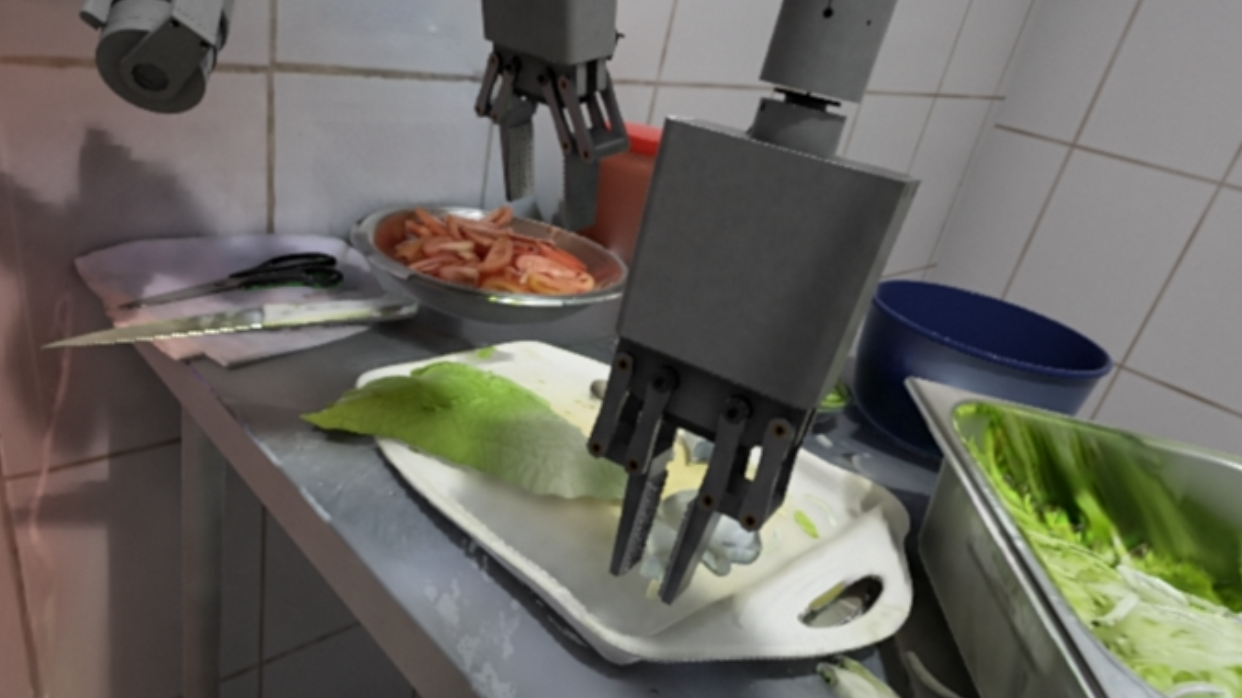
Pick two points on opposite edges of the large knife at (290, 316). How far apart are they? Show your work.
Real size ≈ 26.7 cm
Edge pixels: (62, 340), (416, 303)
Size in pixels = sqrt((416 - 62)^2 + (340 - 303)^2) = 356 px
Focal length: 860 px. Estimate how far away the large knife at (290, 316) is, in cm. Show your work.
Depth = focal length * real size / size in pixels = 860 * 26.7 / 356 = 64.5 cm
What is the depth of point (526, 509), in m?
0.518
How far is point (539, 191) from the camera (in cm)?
101.8
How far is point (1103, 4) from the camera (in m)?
1.582
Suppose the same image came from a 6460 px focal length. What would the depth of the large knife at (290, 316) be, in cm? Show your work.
Depth = focal length * real size / size in pixels = 6460 * 26.7 / 356 = 484.5 cm
